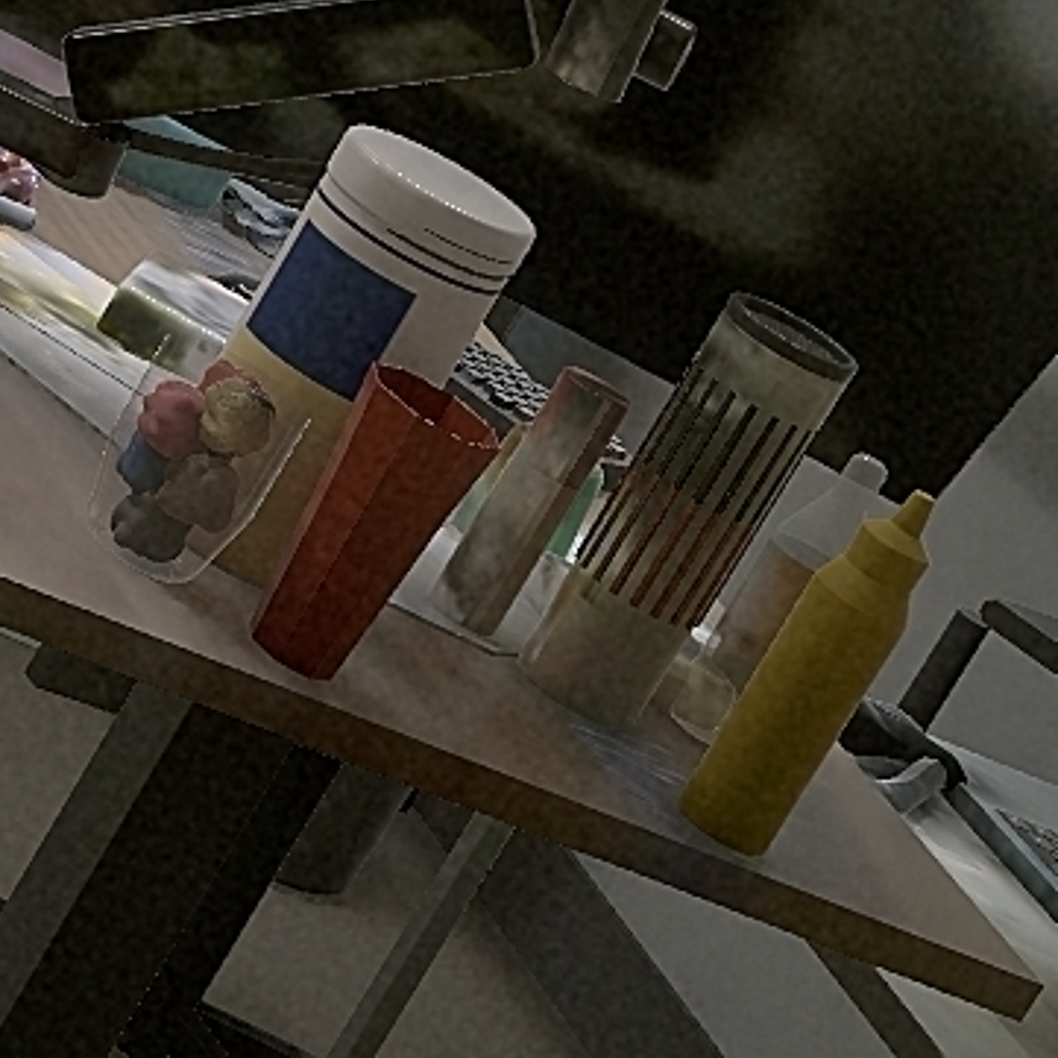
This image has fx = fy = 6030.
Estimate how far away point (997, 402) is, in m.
3.408
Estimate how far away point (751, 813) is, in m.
3.155
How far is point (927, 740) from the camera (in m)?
3.773
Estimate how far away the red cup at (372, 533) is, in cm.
309.1
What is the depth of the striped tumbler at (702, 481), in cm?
324.7
